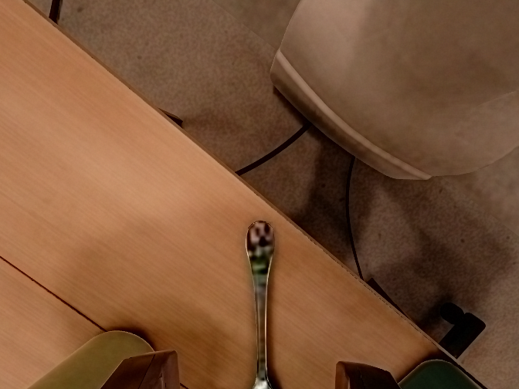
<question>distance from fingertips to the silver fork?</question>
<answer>Around 76 mm, I'd say.</answer>
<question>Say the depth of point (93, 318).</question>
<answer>Roughly 160 mm from the viewpoint.</answer>
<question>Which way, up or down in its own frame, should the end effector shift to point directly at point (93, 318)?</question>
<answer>Move down.</answer>
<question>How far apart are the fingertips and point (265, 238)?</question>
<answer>My estimate: 78 mm.</answer>
